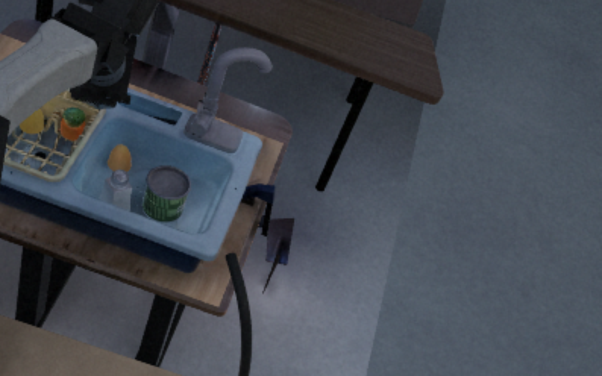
Need depth of point <240, 53> from the camera.
a. 5.1 m
b. 3.2 m
c. 1.3 m
d. 2.0 m
c
Depth reading at the faucet spout at <217, 84>?
a. 1.3 m
b. 0.7 m
a
Let me know whether the clamp at <249, 193> is farther from the camera than 3 m.
a. Yes
b. No
b
So how far away from us is the yellow dish rack at <93, 117> in this picture?
a. 0.8 m
b. 1.3 m
b
What's the depth to point <76, 119>?
a. 1.3 m
b. 0.6 m
a
Is point <141, 21> nearer the camera than point <178, 206>, or is it the reverse?
a. point <141, 21>
b. point <178, 206>
a
